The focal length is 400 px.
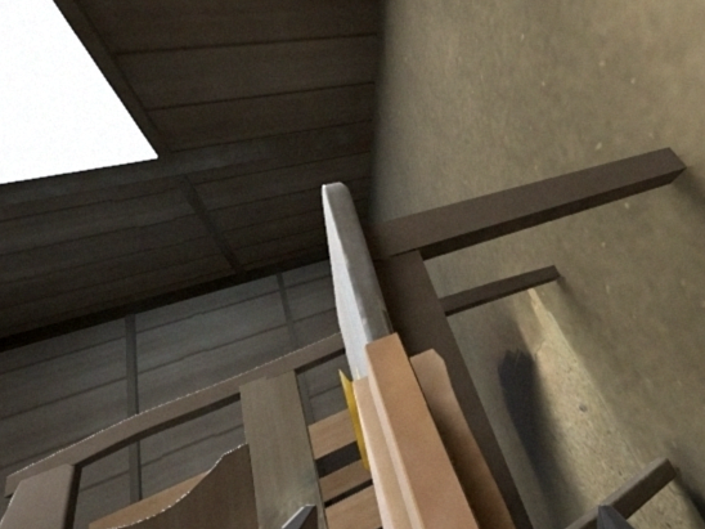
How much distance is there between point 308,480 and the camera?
2.150ft

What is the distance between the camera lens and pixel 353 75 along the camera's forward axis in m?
1.827

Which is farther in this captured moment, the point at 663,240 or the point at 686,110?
the point at 663,240

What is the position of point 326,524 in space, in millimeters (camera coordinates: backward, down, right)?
(-633, 337, -10)

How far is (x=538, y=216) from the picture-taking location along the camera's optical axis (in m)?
0.411

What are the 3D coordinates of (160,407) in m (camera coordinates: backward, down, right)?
(-0.724, 0.192, -0.249)

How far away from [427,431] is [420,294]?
0.284 metres

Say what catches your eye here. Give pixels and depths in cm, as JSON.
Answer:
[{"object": "carved wooden panel", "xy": [422, 431], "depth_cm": 9.6}]

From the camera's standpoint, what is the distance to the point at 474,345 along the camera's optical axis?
1.527 meters

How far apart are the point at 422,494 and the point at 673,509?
0.929 metres

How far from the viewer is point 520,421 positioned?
128.0 centimetres

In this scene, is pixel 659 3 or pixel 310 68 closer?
pixel 659 3

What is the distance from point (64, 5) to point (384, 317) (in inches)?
61.43

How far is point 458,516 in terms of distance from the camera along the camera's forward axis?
8.3cm

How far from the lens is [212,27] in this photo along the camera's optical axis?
151.0 cm

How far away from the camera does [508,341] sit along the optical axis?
1.190m

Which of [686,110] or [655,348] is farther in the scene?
[655,348]

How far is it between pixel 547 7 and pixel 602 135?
25.8cm
